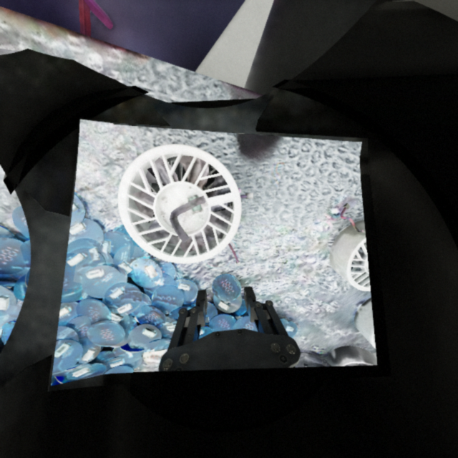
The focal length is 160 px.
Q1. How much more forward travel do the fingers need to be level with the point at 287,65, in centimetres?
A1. 9.1

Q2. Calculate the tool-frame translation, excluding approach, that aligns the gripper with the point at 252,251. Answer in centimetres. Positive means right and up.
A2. 3.1, 4.3

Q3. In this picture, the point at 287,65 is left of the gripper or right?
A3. right

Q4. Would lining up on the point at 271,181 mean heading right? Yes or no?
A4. yes

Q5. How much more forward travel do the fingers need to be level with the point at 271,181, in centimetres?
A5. 1.3

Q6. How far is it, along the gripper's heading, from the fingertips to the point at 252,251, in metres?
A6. 0.013

